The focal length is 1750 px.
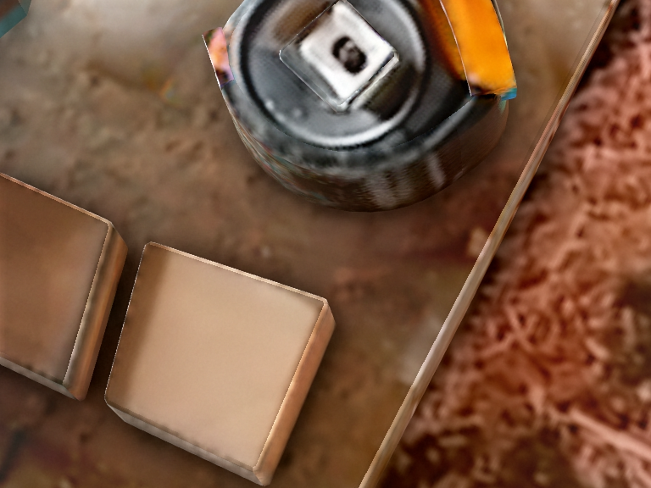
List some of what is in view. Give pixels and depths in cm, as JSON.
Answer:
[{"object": "wooden block", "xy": [210, 331], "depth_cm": 48.6}]

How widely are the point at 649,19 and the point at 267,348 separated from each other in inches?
6.28

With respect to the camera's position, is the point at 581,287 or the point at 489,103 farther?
the point at 581,287

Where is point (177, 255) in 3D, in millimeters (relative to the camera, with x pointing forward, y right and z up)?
(494, -42, -3)

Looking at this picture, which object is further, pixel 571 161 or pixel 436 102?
pixel 571 161

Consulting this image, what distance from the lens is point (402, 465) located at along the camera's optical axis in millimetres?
517

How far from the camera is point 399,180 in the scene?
0.494 m

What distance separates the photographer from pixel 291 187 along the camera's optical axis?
1.695 ft

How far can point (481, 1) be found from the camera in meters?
0.490

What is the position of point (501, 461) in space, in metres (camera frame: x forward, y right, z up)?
(0.515, 0.052, -0.064)

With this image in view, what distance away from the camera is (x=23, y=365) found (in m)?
0.492

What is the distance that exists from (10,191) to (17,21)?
0.051m

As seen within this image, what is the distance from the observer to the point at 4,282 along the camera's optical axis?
500 mm

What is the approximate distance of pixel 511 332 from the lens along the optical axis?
20.65 inches

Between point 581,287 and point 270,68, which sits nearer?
point 270,68

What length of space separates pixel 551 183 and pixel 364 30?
0.081 m

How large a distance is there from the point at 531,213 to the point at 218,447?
4.88 inches

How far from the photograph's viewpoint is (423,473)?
51.6 cm
